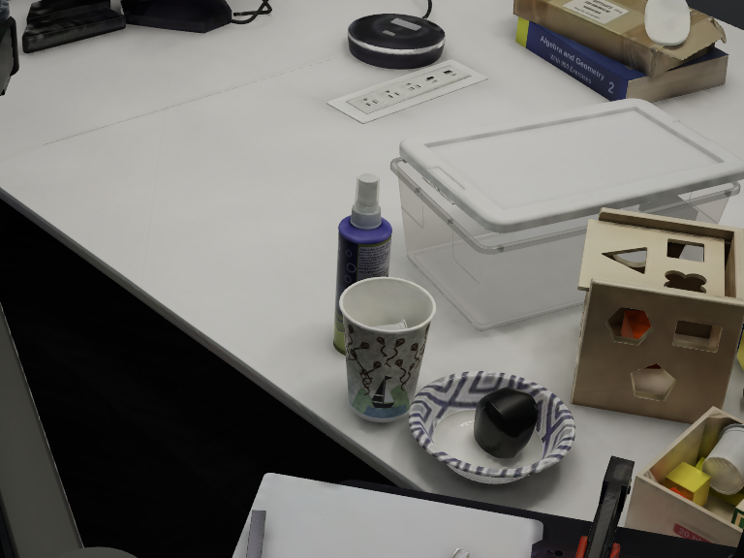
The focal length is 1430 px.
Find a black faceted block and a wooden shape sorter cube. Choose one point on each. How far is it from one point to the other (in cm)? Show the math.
Black faceted block: at (514, 414), depth ≈ 127.4 cm
Wooden shape sorter cube: at (697, 297), depth ≈ 127.8 cm
Gap in the image plane ≈ 19.4 cm
Depth gap = 127.8 - 127.4 = 0.4 cm
Distance = sqrt(gap in the image plane^2 + depth gap^2) = sqrt(19.4^2 + 0.4^2) = 19.4 cm
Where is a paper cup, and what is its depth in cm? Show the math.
Pixel: (393, 374)
Opposite edges: (387, 277), (387, 422)
Apparent span = 422 - 277 = 145 px
Actual span ≈ 13.5 cm
Depth = focal length * actual span / apparent span = 1430 * 13.5 / 145 = 133.1 cm
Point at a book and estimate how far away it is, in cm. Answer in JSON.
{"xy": [680, 77], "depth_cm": 193.9}
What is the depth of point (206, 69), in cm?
194.2
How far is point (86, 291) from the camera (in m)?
2.707
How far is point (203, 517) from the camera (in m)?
2.209
